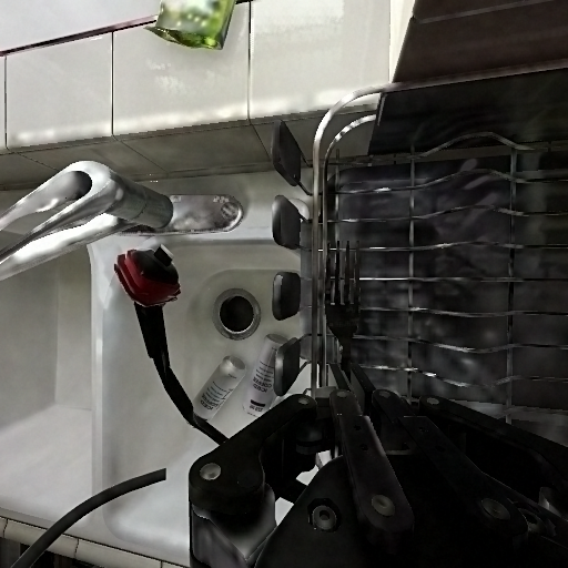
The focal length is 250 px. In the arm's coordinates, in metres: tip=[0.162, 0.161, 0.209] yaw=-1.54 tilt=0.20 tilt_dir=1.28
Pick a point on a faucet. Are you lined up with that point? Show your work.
Faucet: at (204, 210)
Where the gripper would land: (338, 334)
Error right in the picture ≈ -0.174 m
Error up in the picture ≈ 0.157 m
Picture right, in the arm's axes = (cos(yaw), sin(yaw)) = (cos(-1.54), sin(-1.54)) = (0.031, -1.000)
Picture up, in the arm's axes = (-sin(yaw), cos(yaw)) = (1.000, 0.031)
Move = error right × picture right + error up × picture up = -0.174 × (0.031, -1.000) + 0.157 × (1.000, 0.031) = (0.152, 0.179) m
Target = tip + move = (0.162, 0.161) + (0.152, 0.179) = (0.314, 0.340) m
Distance to move = √(0.152² + 0.179²) = 0.235 m
Lined up (within 0.02 m)? 0.235 ≥ 0.02, so no
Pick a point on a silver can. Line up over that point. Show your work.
Silver can: at (216, 383)
Where the gripper would land: (338, 334)
Error right in the picture ≈ -0.238 m
Error up in the picture ≈ -0.143 m
Picture right, in the arm's axes = (cos(yaw), sin(yaw)) = (cos(-1.54), sin(-1.54)) = (0.031, -1.000)
Picture up, in the arm's axes = (-sin(yaw), cos(yaw)) = (1.000, 0.031)
Move = error right × picture right + error up × picture up = -0.238 × (0.031, -1.000) + (-0.143) × (1.000, 0.031) = (-0.150, 0.234) m
Target = tip + move = (0.162, 0.161) + (-0.150, 0.234) = (0.012, 0.395) m
Distance to move = √((-0.150)² + 0.234²) = 0.278 m
Lined up before the move (within 0.02 m)? 0.278 ≥ 0.02, so no
